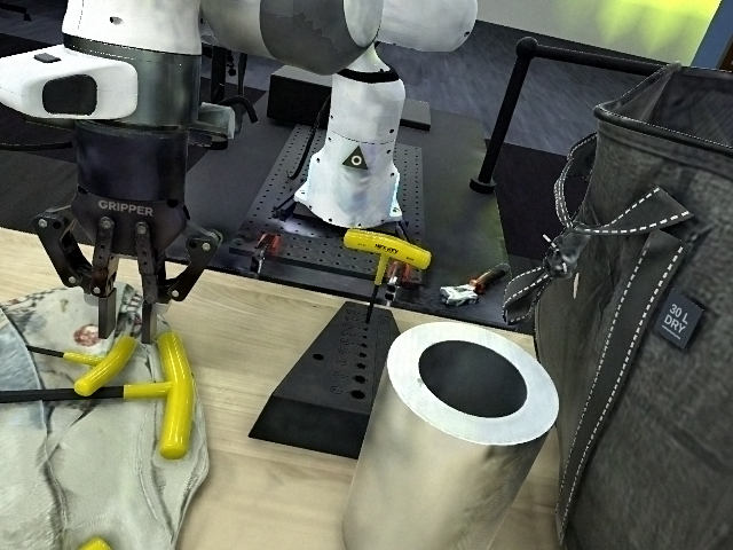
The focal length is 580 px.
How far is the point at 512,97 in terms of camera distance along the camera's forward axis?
1.17 metres

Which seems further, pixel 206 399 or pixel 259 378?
pixel 259 378

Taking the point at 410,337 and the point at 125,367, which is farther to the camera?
the point at 125,367

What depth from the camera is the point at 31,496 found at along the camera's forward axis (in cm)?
36.0

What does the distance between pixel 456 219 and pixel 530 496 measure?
28.76 inches

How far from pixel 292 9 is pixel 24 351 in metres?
0.33

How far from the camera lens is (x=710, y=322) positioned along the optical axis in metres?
0.30

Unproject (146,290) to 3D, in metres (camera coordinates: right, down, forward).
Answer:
(-0.171, 0.012, 0.455)

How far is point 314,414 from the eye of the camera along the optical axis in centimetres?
44.3

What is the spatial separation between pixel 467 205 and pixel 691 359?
36.06 inches

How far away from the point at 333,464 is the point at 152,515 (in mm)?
135

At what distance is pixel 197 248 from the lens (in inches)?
17.49

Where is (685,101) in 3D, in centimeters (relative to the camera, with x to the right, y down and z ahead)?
(26.2, -14.3, 48.1)

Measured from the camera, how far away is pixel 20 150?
0.39 m

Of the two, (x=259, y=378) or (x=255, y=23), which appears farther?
(x=259, y=378)

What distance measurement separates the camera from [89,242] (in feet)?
7.13

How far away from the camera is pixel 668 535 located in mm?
308
